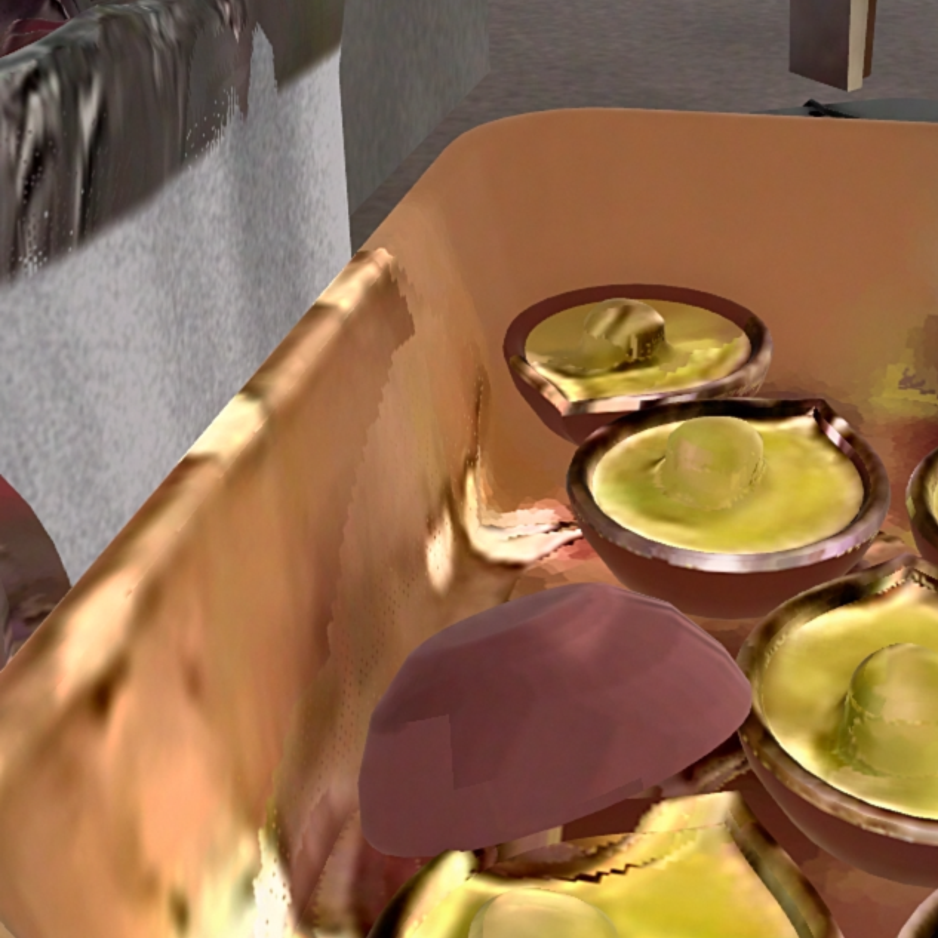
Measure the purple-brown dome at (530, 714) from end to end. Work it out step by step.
Real size: about 6.2 cm
Endpoints: (358, 780), (718, 643)
Size in the image = sqrt((718 - 358)^2 + (780 - 643)^2) = 385 px
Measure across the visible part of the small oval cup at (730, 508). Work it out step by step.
Real size: about 6.6 cm
Endpoints: (575, 517), (890, 500)
Size in the image = sqrt((890 - 575)^2 + (517 - 500)^2) = 315 px
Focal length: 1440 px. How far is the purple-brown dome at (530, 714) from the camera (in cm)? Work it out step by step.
Distance from the camera = focal length * real size / size in the image = 1440 * 6.2 / 385 = 23.2 cm
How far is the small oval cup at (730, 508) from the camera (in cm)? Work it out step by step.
Distance from the camera = focal length * real size / size in the image = 1440 * 6.6 / 315 = 30.2 cm
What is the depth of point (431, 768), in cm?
21.8
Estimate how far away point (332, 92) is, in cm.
73.8
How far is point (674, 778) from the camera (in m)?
0.27
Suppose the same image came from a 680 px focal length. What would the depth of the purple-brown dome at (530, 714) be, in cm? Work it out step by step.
Distance from the camera = focal length * real size / size in the image = 680 * 6.2 / 385 = 11.0 cm
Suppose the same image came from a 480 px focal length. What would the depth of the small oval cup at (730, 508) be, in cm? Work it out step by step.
Distance from the camera = focal length * real size / size in the image = 480 * 6.6 / 315 = 10.1 cm
